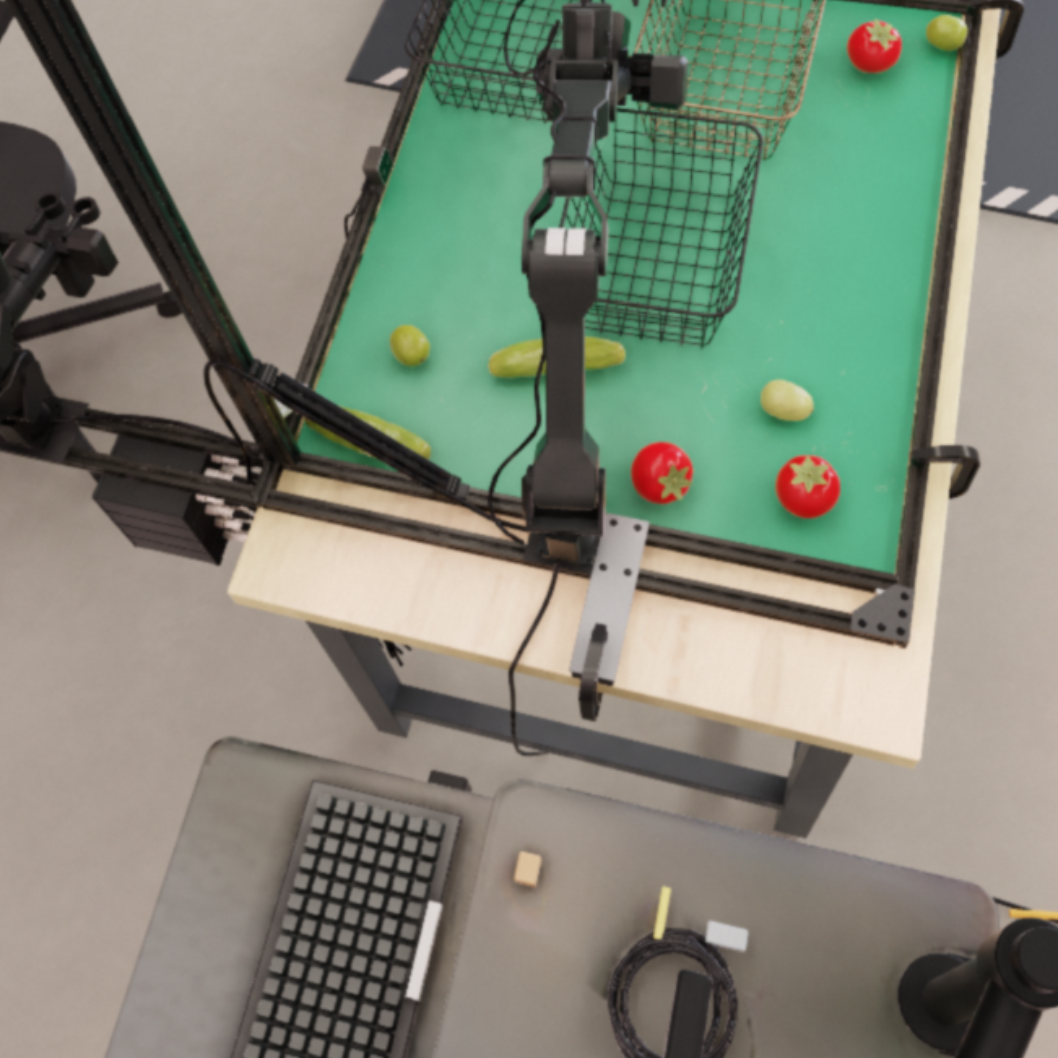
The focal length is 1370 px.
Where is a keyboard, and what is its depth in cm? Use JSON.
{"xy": [351, 862], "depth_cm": 134.4}
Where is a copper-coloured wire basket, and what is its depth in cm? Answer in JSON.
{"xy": [800, 64], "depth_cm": 180.4}
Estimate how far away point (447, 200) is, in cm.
184.0
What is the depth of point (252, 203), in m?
2.820
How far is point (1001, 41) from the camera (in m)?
1.919
